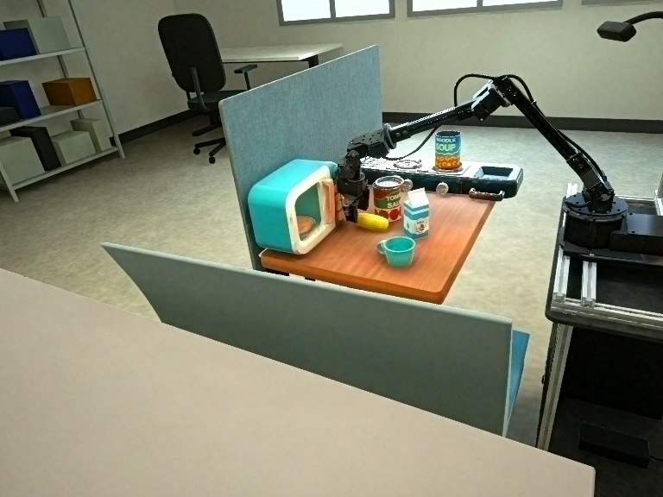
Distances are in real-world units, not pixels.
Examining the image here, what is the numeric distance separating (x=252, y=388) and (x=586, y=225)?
2.101ft

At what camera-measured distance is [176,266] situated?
791mm

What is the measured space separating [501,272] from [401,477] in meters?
1.668

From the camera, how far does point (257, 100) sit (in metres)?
0.910

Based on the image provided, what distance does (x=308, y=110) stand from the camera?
1.075 m

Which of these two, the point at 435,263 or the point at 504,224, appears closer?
the point at 435,263

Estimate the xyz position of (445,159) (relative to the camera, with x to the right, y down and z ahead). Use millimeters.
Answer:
(284, -223, 1153)

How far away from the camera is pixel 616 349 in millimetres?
1065

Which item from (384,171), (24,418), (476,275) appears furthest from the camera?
(476,275)

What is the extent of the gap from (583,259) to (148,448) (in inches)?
29.97

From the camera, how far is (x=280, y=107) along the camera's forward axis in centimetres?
97.8

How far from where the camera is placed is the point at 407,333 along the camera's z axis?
2.168 ft

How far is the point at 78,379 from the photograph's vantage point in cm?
65.4

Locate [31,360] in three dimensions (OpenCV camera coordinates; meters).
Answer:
(-0.455, 0.170, 0.700)

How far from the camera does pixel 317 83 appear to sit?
108.9 cm

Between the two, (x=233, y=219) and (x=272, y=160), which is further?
(x=233, y=219)

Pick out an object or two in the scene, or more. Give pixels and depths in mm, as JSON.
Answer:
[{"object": "noodle soup can", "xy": [447, 159], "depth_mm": 1151}, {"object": "teal cup", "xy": [397, 254], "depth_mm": 855}]

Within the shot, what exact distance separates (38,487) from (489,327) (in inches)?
21.64
